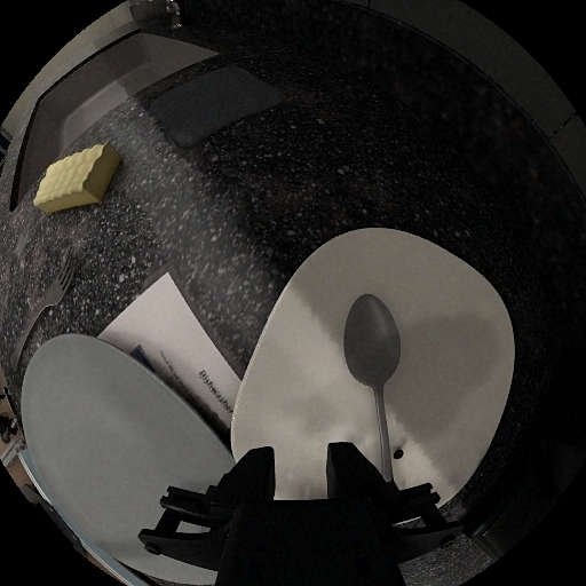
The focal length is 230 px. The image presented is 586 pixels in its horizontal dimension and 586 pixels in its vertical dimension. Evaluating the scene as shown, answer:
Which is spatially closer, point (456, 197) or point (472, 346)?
point (472, 346)

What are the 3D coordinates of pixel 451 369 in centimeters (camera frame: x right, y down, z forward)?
(12.0, 5.8, 14.0)

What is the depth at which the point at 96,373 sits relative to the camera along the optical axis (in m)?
0.117

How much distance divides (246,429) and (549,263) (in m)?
0.352

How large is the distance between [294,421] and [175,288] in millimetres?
116

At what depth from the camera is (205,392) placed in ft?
0.440

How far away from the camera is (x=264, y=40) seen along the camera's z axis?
8.75 inches

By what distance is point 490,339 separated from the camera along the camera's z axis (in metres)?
0.140

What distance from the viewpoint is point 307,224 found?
15.8 cm

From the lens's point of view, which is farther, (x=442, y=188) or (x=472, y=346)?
(x=442, y=188)

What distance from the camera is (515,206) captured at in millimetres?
163

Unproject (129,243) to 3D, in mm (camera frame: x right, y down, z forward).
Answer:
(-128, -39, 149)

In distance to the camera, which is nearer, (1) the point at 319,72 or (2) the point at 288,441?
(2) the point at 288,441

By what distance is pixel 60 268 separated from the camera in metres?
0.140

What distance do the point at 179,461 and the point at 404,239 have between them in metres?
0.215

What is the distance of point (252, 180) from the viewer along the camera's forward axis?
0.534 ft

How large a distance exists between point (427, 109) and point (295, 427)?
1.119ft
